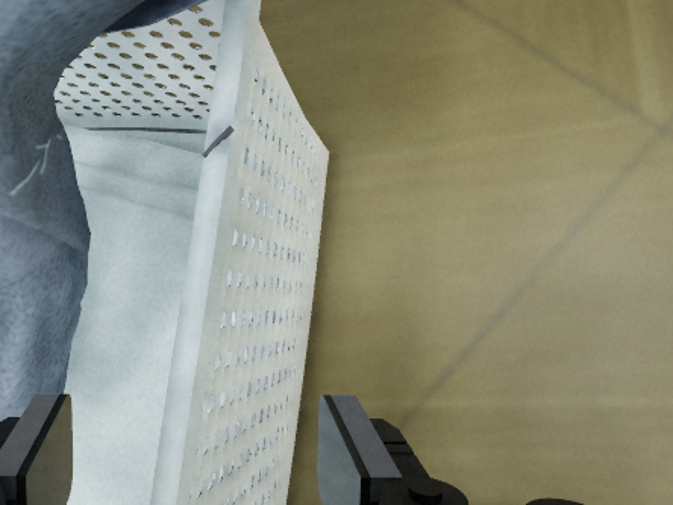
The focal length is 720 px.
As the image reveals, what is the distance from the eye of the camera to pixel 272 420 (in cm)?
35.9

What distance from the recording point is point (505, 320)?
414 millimetres

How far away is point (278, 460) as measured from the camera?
38.4 cm

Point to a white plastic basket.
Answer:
(202, 291)

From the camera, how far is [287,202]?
1.117ft

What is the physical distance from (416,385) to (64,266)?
234 millimetres

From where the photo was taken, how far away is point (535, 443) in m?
0.407

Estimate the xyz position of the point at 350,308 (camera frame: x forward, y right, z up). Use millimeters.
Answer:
(433, 2, -31)

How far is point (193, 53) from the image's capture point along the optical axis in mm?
331

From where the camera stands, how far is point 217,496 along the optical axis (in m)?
0.283

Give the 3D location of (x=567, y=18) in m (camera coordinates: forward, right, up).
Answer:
(0.419, 0.120, 0.129)

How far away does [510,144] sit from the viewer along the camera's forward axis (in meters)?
0.420
